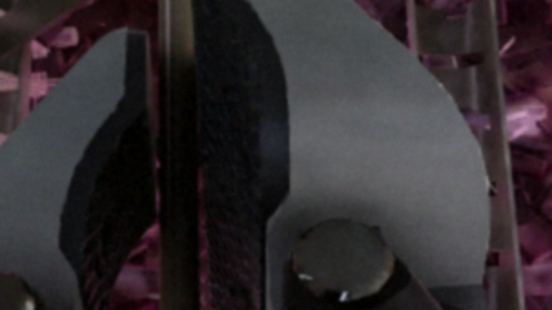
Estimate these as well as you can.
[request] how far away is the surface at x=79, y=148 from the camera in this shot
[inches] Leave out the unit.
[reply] 4.1
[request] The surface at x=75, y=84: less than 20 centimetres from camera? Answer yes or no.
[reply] yes
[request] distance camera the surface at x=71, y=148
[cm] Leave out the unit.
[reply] 10.3
